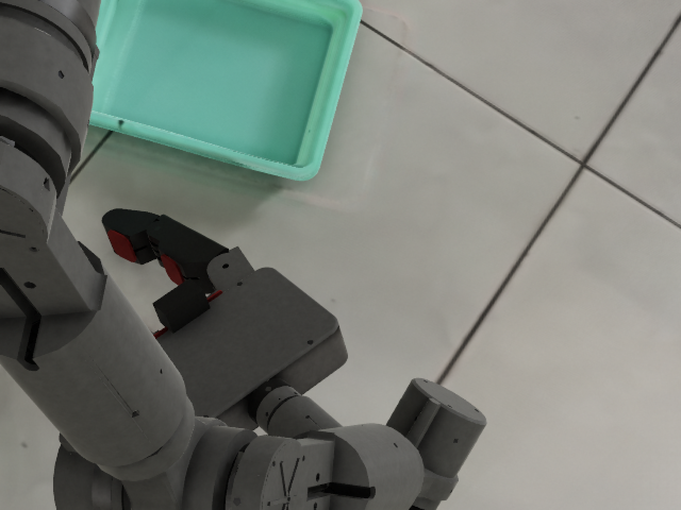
> i need the depth for the point at x=106, y=29
I need it in metres.
1.67 m, roughly.
> Calculate the distance from the point at x=209, y=143 to the point at x=417, y=427. I need it in metres.
Straight line: 0.52 m.
> What's farther from the viewpoint: the point at x=453, y=419 or the point at x=130, y=90?
I think the point at x=130, y=90.
